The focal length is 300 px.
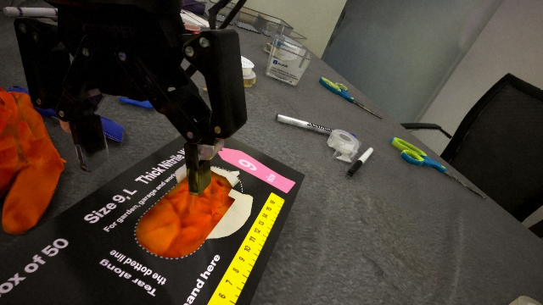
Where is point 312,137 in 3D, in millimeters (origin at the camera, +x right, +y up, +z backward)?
(74, 27, -550)

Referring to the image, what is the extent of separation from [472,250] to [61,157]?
0.526 m

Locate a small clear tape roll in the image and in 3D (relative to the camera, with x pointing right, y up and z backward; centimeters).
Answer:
[344, 147], at (12.1, 0.8, -50.2)

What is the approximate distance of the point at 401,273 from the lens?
338 millimetres

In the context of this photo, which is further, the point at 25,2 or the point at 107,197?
the point at 25,2

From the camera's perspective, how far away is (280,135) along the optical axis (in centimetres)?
51.1

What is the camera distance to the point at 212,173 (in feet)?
0.906

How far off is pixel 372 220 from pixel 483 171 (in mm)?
1120

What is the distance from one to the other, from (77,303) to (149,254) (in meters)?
0.042

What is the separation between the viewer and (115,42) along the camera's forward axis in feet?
0.571

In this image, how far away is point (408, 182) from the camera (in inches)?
21.11

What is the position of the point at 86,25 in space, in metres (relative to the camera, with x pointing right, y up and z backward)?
(-0.107, 0.073, -0.176)

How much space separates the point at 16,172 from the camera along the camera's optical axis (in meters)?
0.250

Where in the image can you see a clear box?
[292, 65]

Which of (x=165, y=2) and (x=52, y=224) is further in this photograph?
(x=52, y=224)

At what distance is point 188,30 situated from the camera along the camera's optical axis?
29.42 inches

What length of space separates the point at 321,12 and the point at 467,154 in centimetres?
87.5

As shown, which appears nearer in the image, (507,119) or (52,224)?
(52,224)

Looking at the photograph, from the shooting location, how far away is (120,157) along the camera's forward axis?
13.08 inches
